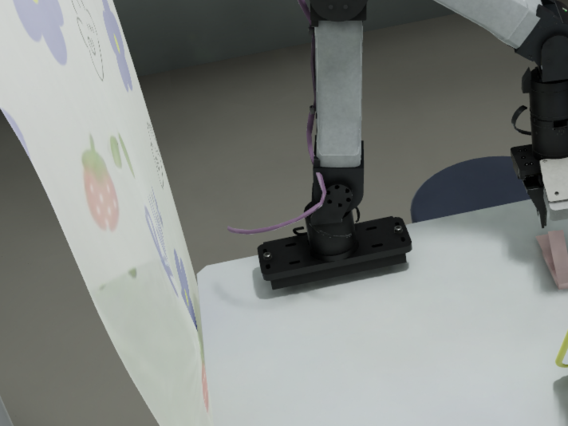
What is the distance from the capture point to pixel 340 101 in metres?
1.244

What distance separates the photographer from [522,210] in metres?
1.465

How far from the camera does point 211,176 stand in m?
3.086

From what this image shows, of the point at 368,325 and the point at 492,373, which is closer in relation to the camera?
the point at 492,373

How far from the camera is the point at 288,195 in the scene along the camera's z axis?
294.2cm

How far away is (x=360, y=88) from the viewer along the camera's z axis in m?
1.242

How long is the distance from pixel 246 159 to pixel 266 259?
1.766 metres

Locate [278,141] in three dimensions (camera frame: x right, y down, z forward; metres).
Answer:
(-0.018, -0.215, 3.190)

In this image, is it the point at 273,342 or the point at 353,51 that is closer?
the point at 353,51

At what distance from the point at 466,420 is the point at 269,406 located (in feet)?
0.754

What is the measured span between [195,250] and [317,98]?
1.576 metres

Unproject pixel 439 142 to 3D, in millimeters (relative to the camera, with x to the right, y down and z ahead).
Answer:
(449, -203, 3042)

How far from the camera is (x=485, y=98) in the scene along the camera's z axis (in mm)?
3205

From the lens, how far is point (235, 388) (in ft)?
4.143

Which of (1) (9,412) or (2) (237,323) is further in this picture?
(1) (9,412)

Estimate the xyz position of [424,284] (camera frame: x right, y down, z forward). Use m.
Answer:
(0.182, 0.093, 1.367)

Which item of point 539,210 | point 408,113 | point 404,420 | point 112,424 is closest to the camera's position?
point 404,420

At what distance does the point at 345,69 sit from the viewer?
1220mm

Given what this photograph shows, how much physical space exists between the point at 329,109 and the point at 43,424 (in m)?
1.373

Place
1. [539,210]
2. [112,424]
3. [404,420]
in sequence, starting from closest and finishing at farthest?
[404,420] < [539,210] < [112,424]

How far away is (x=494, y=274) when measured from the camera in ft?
4.461

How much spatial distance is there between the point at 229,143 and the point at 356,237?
1864mm

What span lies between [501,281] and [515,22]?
1.144 feet
